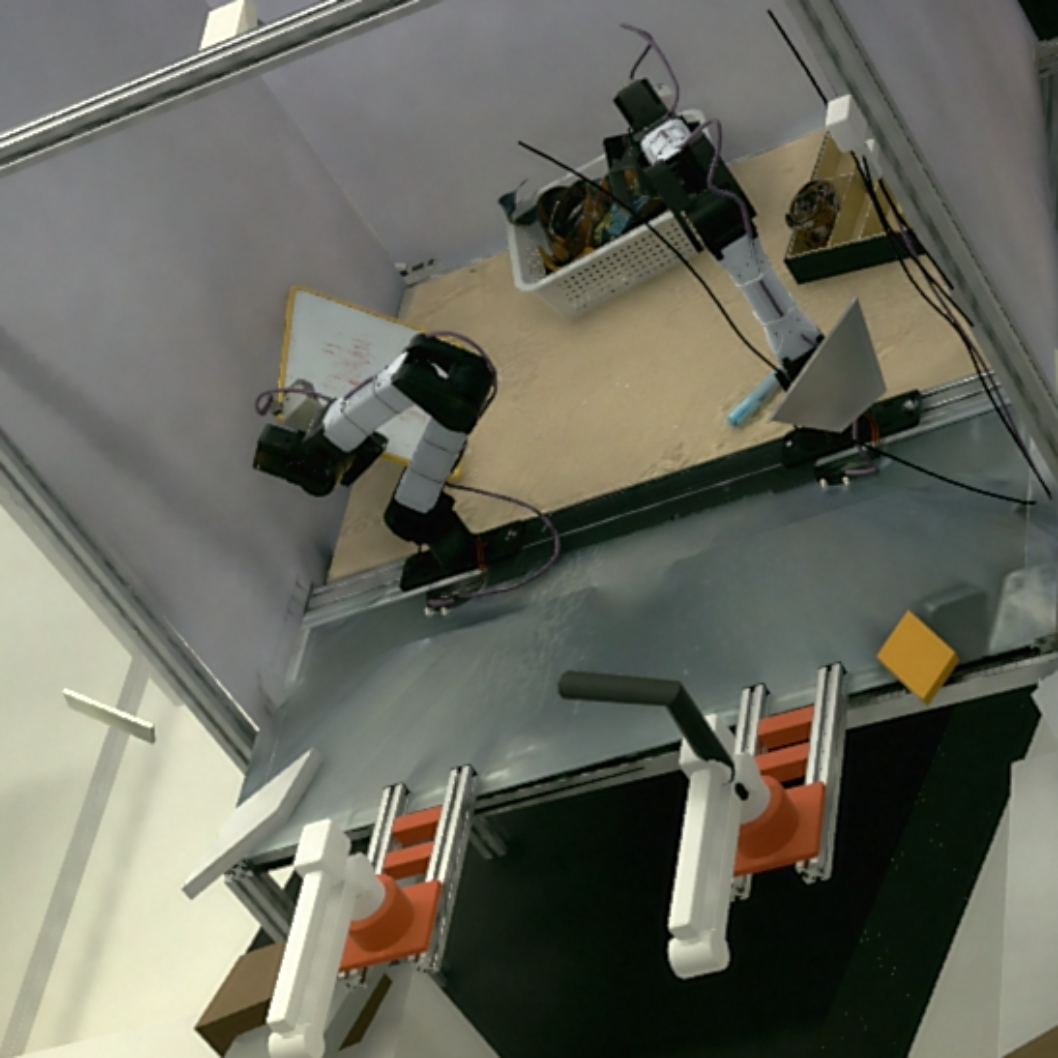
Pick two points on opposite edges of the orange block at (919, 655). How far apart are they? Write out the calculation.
True size ≈ 7.1 cm
Opposite edges: (898, 678), (937, 636)
Apparent size = √((937 - 898)² + (678 - 636)²) = 57 px
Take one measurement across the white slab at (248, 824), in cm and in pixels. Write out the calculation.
True size ≈ 22.9 cm
Opposite edges: (189, 874), (318, 767)
Apparent size = √((318 - 189)² + (874 - 767)²) = 168 px
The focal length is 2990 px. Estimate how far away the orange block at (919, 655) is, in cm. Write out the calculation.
Distance from the camera = focal length · true size / apparent size = 2990 · 7.1 / 57 = 372.4 cm
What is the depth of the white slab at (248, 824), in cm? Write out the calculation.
Distance from the camera = focal length · true size / apparent size = 2990 · 22.9 / 168 = 407.6 cm
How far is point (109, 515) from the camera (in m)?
4.025
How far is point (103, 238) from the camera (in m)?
4.202
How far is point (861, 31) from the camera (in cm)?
347.4
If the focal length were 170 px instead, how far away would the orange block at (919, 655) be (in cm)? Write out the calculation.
Distance from the camera = focal length · true size / apparent size = 170 · 7.1 / 57 = 21.2 cm
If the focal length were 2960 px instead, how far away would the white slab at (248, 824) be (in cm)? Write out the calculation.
Distance from the camera = focal length · true size / apparent size = 2960 · 22.9 / 168 = 403.5 cm
